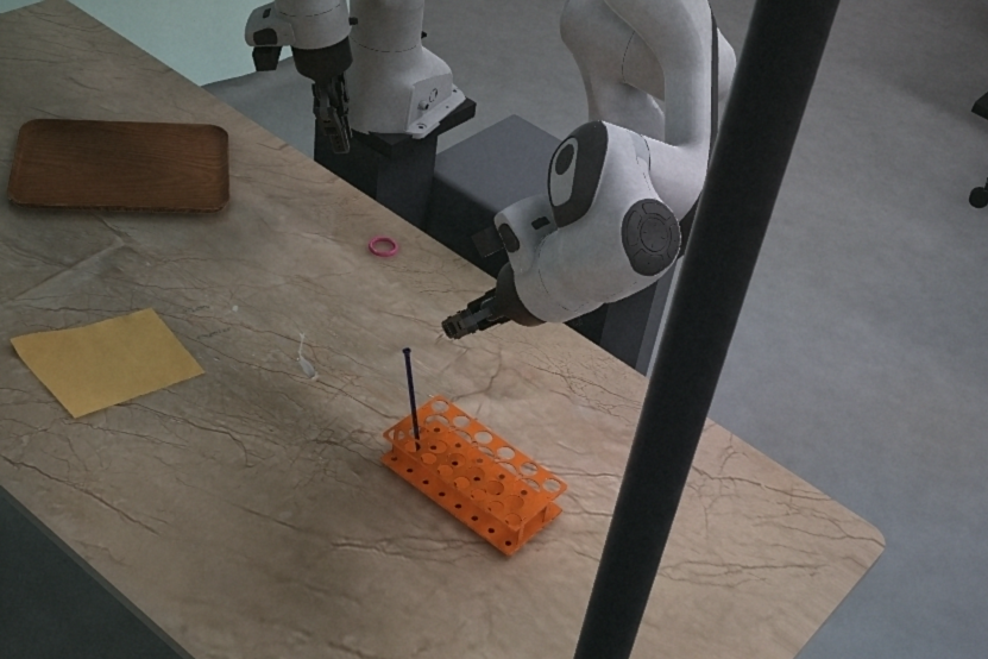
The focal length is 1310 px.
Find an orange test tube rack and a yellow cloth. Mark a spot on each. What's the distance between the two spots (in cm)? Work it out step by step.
Orange test tube rack: at (520, 513), depth ≈ 148.5 cm
Yellow cloth: at (119, 369), depth ≈ 161.0 cm
Gap across the image ≈ 52.5 cm
Depth gap = 161.0 - 148.5 = 12.5 cm
Distance = sqrt(gap across the image^2 + depth gap^2) = sqrt(52.5^2 + 12.5^2) = 54.0 cm
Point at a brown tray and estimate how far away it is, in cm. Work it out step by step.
Location: (69, 174)
Opposite edges: (13, 163), (229, 169)
Span in the image = sqrt((229 - 13)^2 + (169 - 163)^2) = 216 px
Real span ≈ 29.6 cm
Depth = focal length * real span / span in the image = 1310 * 29.6 / 216 = 179.5 cm
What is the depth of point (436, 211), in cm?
224.1
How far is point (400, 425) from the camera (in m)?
1.55
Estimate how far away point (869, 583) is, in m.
2.57
